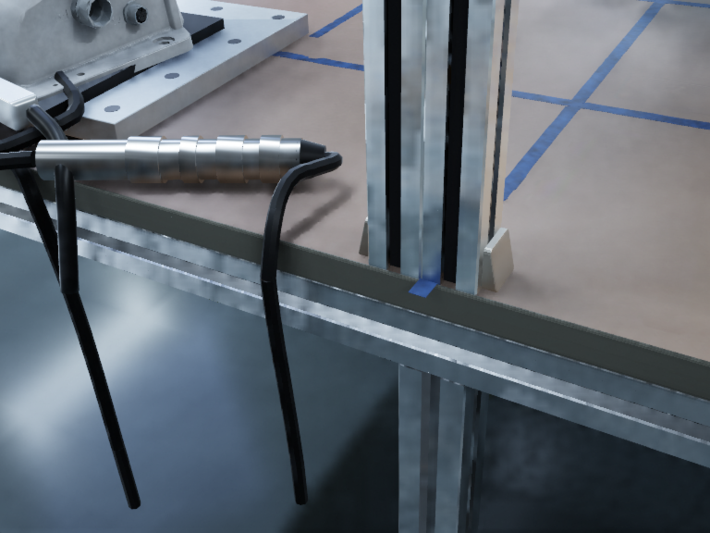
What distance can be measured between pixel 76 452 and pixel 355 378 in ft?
1.589

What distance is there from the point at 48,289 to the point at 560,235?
4.901ft

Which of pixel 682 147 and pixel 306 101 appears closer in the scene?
pixel 682 147

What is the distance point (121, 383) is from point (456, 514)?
1.101m

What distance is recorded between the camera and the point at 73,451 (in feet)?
4.508

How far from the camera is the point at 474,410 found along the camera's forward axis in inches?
19.90

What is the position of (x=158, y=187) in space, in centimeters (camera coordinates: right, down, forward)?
(-12.1, -4.9, 52.2)

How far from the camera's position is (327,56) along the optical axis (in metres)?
0.694

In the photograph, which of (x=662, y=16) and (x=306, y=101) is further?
(x=662, y=16)

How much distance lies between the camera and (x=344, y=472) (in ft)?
4.351

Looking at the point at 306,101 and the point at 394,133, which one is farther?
the point at 306,101

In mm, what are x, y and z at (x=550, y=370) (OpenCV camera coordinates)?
(95, 51, 424)

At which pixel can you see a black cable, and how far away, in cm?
(282, 197), 46.1 cm

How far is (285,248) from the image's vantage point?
470mm

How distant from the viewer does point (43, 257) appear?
6.083ft

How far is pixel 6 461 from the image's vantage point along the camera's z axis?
1.358 meters

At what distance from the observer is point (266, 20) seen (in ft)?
2.368
